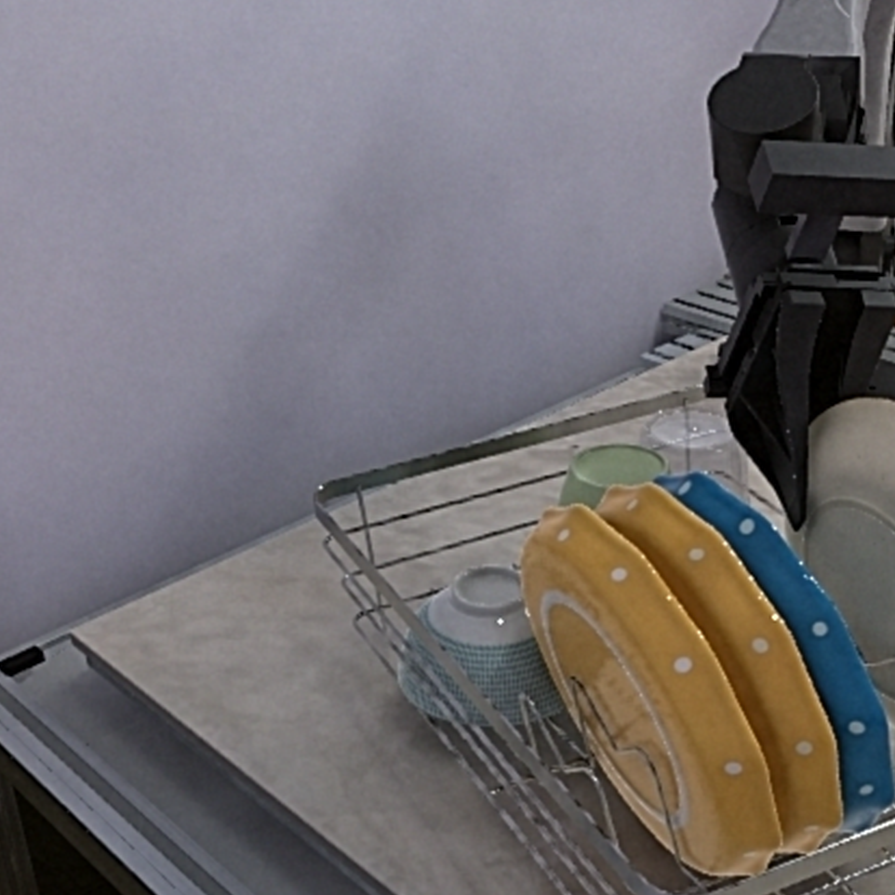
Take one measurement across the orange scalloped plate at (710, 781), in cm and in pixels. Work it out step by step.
Physical size ≈ 18.3 cm
Edge pixels: (554, 508), (738, 875)
Apparent size = √((738 - 554)² + (875 - 508)²) = 411 px
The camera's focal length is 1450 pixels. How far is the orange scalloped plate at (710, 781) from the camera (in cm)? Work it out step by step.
Depth = focal length × physical size / apparent size = 1450 × 18.3 / 411 = 64.6 cm
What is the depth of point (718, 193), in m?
0.836
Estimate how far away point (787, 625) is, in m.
0.624
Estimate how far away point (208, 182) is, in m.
1.029
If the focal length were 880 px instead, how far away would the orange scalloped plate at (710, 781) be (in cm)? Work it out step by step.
Depth = focal length × physical size / apparent size = 880 × 18.3 / 411 = 39.2 cm
